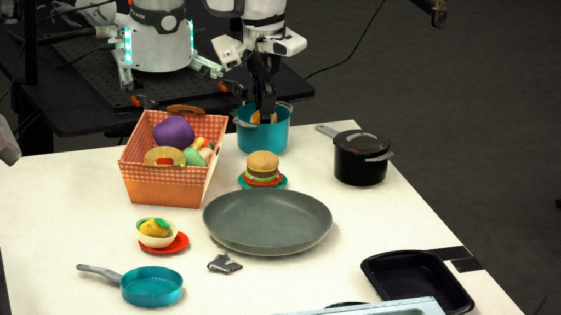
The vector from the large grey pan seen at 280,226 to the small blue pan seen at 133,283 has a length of 0.35 m.
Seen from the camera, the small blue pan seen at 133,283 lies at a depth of 3.45 m.
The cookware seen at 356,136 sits 3.83 m from the camera.
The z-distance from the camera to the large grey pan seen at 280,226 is 3.66 m.
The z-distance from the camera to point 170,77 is 4.19 m.
